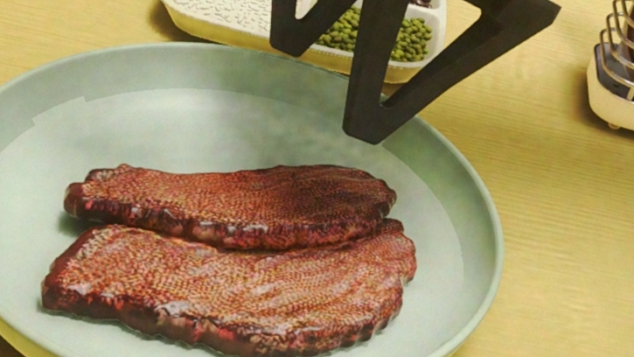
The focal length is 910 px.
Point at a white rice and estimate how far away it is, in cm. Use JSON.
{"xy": [240, 0], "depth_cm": 51.3}
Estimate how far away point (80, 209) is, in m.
0.329
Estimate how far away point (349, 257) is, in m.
0.345
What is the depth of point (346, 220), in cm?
34.7
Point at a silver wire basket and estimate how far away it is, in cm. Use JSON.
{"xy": [609, 72], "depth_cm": 49.9}
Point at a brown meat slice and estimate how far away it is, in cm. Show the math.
Position in the image: (263, 199)
Opposite edges: (63, 205), (392, 207)
Apparent size = sqrt((392 - 63)^2 + (207 - 205)^2) = 329 px
True size: about 12.8 cm
Distance from the camera = focal length * true size / apparent size = 910 * 12.8 / 329 = 35.4 cm
